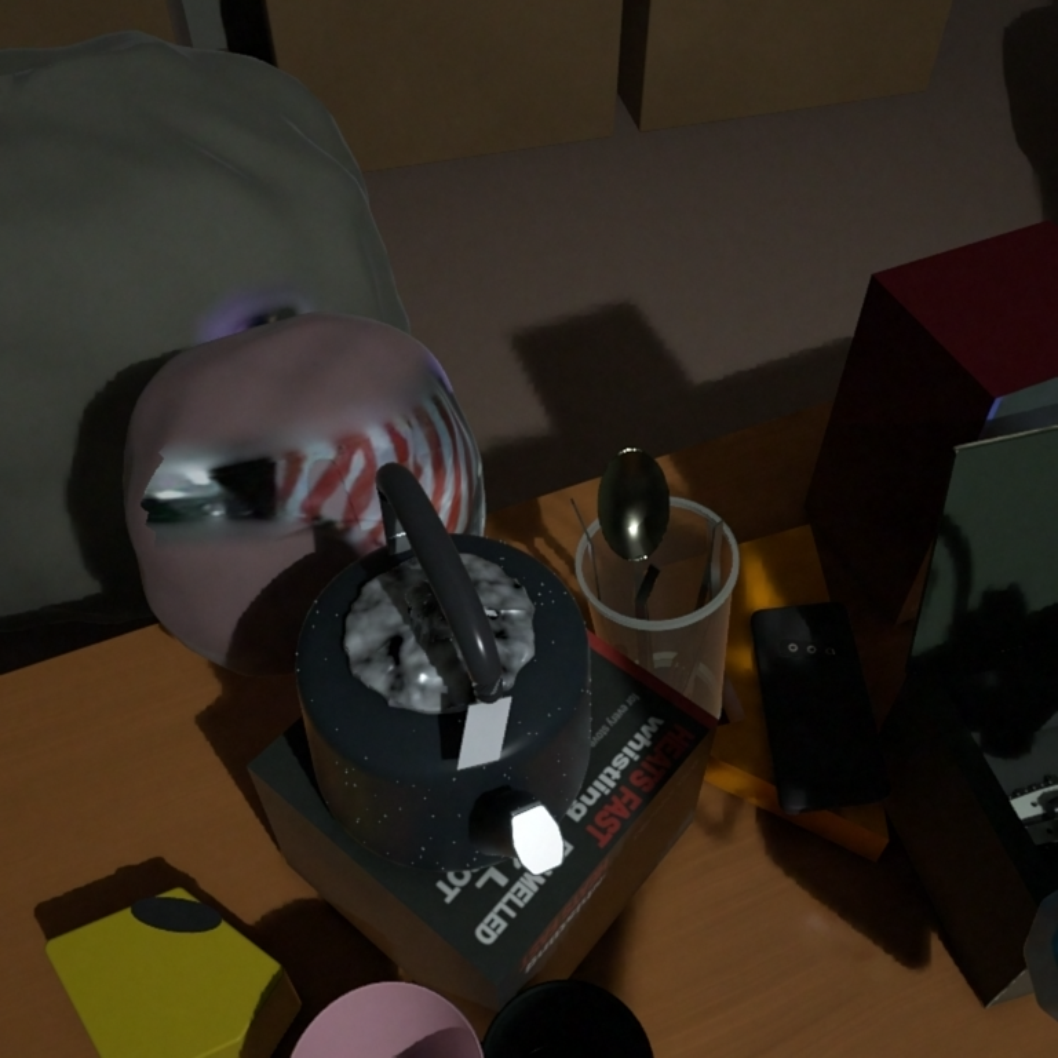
(1) For my lab report, what is the width of the black power bank? A rough figure will do. Tell me briefly.
Solution: roughly 7 centimetres
(2) I need to know which is nearer the camera, the black speckled kettle near (500,747) or the big spoon. Tell me briefly.
Solution: It's the black speckled kettle.
